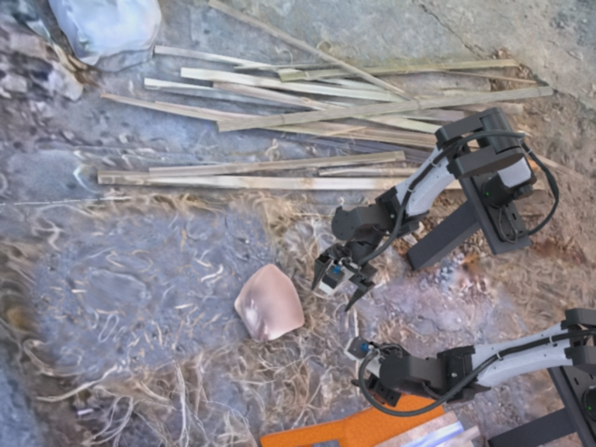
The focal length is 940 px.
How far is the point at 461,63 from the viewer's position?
247.6cm

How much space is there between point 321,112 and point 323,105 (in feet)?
0.083

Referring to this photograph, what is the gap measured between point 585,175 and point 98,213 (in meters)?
1.315

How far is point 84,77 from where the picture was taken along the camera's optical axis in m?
2.113

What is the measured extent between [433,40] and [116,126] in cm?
90.1

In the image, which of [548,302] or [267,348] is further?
[548,302]

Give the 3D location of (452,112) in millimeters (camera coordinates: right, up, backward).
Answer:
(388, 279, -2368)

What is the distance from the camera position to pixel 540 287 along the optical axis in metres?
2.293

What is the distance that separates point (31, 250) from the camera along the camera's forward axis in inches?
74.12

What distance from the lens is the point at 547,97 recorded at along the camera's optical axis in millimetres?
2591

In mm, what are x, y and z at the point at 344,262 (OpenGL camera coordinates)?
(87, -73, -1746)

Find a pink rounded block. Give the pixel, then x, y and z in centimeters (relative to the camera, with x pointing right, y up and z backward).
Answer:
[278, 302], at (-4.2, -16.6, -198.0)

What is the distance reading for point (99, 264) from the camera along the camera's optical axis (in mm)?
1931

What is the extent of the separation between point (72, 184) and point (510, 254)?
106.0 cm

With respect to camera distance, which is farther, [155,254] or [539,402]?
[539,402]

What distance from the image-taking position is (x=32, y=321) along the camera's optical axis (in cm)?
182.4

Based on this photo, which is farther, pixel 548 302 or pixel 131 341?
pixel 548 302

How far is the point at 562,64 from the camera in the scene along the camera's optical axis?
2651mm
